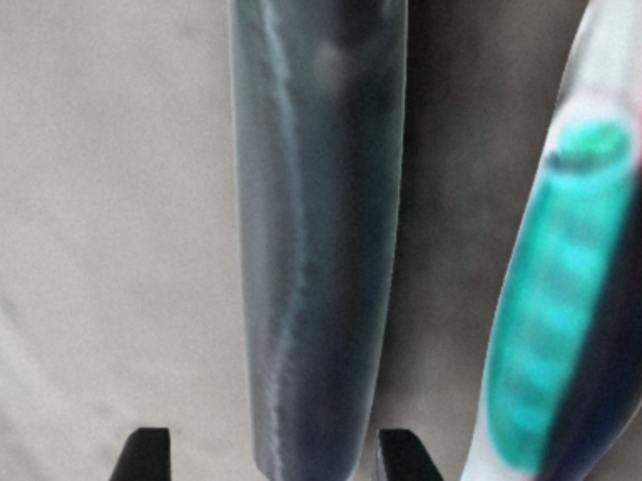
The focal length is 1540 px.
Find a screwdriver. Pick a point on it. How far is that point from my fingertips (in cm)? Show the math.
Where the fingertips would meet: at (270, 470), depth ≈ 13.5 cm
Screwdriver: at (325, 2), depth ≈ 10.1 cm
Ahead = object depth - fingertip depth = 10.1 - 13.5 = -3.4 cm
Right of the fingertips ≈ 0.2 cm
Down from the fingertips ≈ -3.6 cm
Straight-line distance = sqrt(ahead^2 + right^2 + down^2) = sqrt((-3.4)^2 + 0.2^2 + (-3.6)^2) = 5.0 cm
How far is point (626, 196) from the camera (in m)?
0.110
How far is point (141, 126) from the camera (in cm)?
13.0
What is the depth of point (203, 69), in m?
0.124
